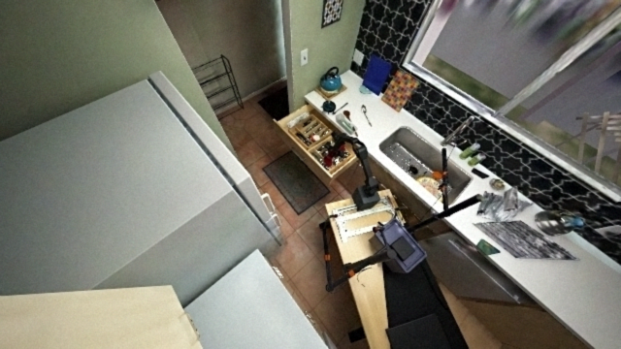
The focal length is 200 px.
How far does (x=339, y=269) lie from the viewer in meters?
2.115

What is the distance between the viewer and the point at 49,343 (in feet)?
1.170

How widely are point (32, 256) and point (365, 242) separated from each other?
159.6 cm

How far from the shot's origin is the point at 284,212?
2.367 m

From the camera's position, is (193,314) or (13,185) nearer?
(13,185)

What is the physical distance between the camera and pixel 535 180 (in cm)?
146.0

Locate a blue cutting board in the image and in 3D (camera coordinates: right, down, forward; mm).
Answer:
[375,68], at (605, -996, 1877)

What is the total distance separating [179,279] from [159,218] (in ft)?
1.476

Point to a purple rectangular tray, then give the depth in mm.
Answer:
(395, 226), 1385 mm

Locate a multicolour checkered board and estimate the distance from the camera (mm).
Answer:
(394, 89), 1858 mm

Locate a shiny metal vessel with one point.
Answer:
(546, 221)

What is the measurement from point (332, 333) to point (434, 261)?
1175 millimetres

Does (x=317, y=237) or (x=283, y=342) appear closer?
(x=283, y=342)

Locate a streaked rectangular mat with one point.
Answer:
(535, 242)

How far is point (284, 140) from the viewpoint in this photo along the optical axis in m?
1.963

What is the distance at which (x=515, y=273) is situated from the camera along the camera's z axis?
4.303ft

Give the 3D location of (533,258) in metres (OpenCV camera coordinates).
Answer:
(1.490, 0.562, 1.340)

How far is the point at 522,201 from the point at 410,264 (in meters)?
1.096

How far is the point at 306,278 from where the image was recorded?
2.061m

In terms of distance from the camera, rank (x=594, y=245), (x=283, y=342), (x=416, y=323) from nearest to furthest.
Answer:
(x=283, y=342) < (x=416, y=323) < (x=594, y=245)

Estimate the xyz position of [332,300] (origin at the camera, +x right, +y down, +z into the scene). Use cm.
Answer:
(21.6, 124.6, 198.5)

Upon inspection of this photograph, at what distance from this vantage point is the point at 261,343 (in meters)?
1.097

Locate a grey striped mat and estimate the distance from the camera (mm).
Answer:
(488, 207), 1510 mm
